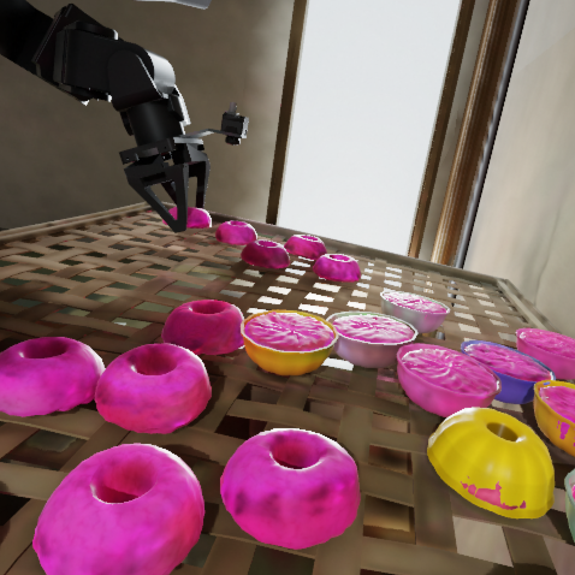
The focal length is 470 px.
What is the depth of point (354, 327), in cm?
33.3
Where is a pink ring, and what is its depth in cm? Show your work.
Location: (143, 498)
Edge pixels: (69, 474), (169, 574)
Size in pixels = √((169 − 69)² + (574 − 474)²) = 141 px
Physical size ≈ 5.0 cm
Distance from the camera = focal length × physical size ÷ size in pixels = 470 × 5.0 ÷ 141 = 16.7 cm
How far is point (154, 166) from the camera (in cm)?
51.3
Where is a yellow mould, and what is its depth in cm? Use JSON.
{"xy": [526, 470], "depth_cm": 21.6}
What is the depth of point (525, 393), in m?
0.308
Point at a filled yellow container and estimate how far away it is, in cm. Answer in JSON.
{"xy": [550, 427], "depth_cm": 27.3}
